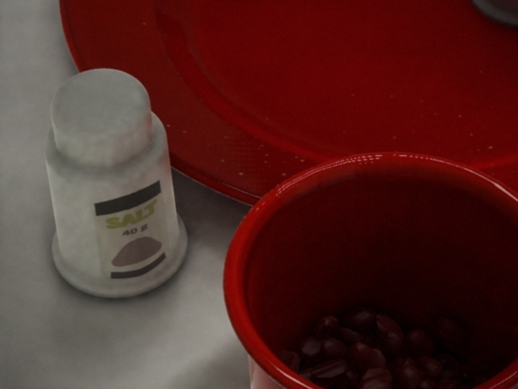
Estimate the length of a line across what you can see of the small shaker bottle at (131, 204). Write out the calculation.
True size: about 3.8 cm
Endpoints: (54, 215), (174, 199)
Size in pixels = sqrt((174 - 54)^2 + (215 - 199)^2) = 121 px
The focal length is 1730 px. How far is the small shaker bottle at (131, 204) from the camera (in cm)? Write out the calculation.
Depth = focal length * true size / size in pixels = 1730 * 3.8 / 121 = 54.3 cm
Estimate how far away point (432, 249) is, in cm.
50.9
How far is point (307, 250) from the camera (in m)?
0.503
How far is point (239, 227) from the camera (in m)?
0.475
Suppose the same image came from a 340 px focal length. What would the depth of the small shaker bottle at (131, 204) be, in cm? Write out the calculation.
Depth = focal length * true size / size in pixels = 340 * 3.8 / 121 = 10.7 cm
